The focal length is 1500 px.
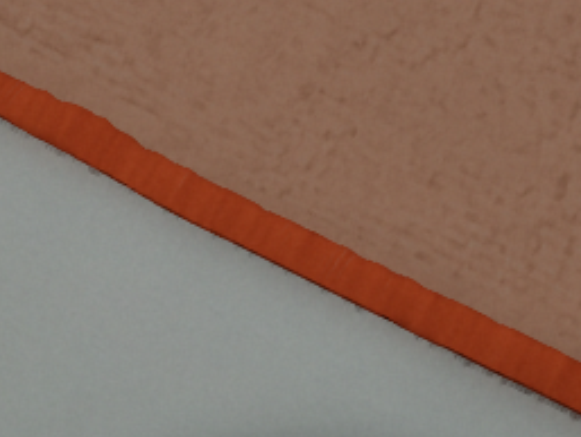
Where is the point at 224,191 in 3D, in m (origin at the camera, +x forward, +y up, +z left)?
(0.208, 0.004, 0.009)

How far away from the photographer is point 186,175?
0.210 m

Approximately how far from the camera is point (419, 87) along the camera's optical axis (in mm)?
208

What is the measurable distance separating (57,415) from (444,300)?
0.180 ft

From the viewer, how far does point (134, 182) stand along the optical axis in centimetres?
21.3

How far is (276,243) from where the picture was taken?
205 mm

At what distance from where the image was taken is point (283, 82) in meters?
0.212

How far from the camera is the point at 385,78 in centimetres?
21.0

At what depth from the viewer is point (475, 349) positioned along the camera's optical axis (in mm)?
194

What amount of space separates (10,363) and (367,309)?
0.165ft

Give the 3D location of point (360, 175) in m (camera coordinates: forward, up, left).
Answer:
(0.205, 0.006, -0.010)

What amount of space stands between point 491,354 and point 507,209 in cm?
2.0

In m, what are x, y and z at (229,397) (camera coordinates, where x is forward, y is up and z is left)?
(0.202, -0.024, 0.008)

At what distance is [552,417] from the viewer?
192 mm

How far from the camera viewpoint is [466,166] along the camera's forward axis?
0.663 ft
